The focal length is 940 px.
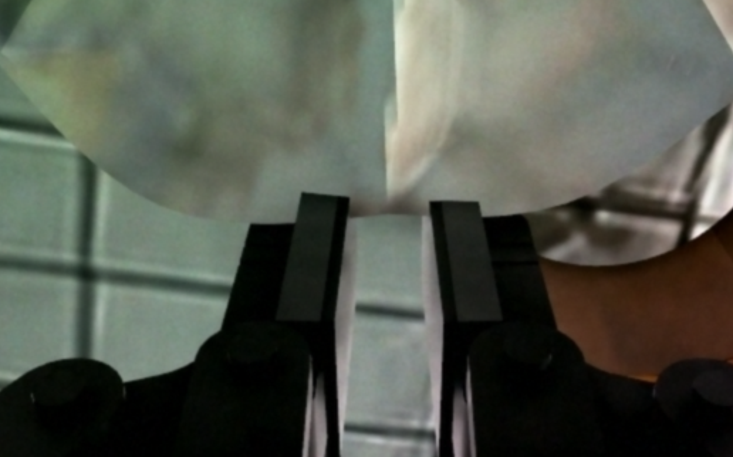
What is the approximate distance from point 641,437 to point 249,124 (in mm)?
66

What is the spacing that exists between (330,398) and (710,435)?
0.04 metres

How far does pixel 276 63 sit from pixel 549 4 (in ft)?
0.12

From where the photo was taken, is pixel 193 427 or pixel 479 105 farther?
pixel 479 105

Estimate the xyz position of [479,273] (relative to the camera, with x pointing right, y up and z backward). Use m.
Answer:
(0.013, -0.005, -0.112)

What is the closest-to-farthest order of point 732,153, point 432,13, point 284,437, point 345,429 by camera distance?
point 284,437 < point 432,13 < point 732,153 < point 345,429

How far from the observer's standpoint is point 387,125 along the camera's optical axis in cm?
11.9

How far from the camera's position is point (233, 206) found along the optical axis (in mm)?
127

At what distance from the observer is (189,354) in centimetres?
24.9

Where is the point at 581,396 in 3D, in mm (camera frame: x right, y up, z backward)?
(21, -17, -93)

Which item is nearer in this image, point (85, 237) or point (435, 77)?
point (435, 77)

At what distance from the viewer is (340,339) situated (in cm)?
11.3

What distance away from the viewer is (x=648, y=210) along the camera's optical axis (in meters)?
0.23

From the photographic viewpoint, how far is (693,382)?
9.2cm

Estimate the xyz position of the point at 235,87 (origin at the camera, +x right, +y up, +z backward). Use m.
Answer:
(-0.018, 0.019, -0.127)

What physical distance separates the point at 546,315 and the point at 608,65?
3.5 cm

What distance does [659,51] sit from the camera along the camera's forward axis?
0.12 meters

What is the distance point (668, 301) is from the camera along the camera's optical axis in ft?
0.71

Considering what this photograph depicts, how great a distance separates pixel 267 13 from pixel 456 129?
0.03 meters

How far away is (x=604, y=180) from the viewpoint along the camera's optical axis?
0.12 meters

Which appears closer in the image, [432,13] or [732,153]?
[432,13]

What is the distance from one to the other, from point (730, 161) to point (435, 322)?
13.4 centimetres

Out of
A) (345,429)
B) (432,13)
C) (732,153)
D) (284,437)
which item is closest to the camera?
(284,437)
